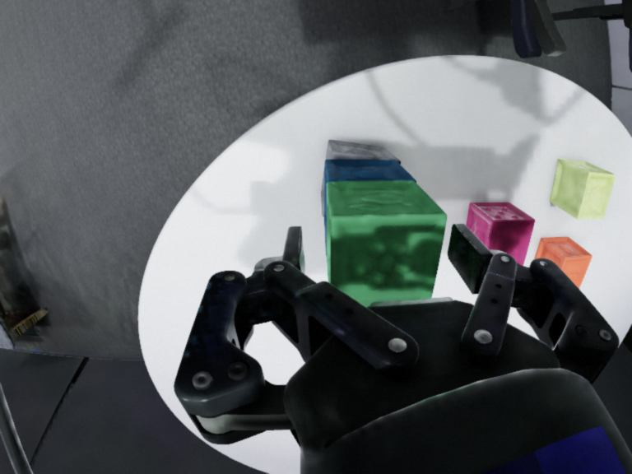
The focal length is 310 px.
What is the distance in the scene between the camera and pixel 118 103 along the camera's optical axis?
2.966 feet

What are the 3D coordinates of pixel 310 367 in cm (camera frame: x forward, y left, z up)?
(7.8, 0.1, -3.5)

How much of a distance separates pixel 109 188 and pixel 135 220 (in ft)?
0.567

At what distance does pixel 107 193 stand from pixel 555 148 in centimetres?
137.7

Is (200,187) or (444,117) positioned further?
(200,187)

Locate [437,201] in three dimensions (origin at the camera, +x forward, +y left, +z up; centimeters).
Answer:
(30.0, -12.3, 3.6)

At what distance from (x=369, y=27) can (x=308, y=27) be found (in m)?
0.190

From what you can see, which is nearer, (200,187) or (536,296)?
(536,296)

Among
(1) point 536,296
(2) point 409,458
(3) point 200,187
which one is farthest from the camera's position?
(3) point 200,187

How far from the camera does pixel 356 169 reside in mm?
204

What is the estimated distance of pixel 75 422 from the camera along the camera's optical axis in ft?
3.613

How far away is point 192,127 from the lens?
0.963m

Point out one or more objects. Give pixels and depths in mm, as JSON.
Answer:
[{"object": "yellow-green cube", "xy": [581, 194], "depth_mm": 243}, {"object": "blue cube", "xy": [378, 171], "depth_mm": 199}, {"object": "grey cube", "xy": [346, 149], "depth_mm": 246}]

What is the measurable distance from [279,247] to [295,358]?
0.571 feet

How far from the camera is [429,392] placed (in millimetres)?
67

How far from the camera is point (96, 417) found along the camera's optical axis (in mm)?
1143

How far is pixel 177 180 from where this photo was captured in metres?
1.052

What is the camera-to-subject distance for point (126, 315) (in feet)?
4.523
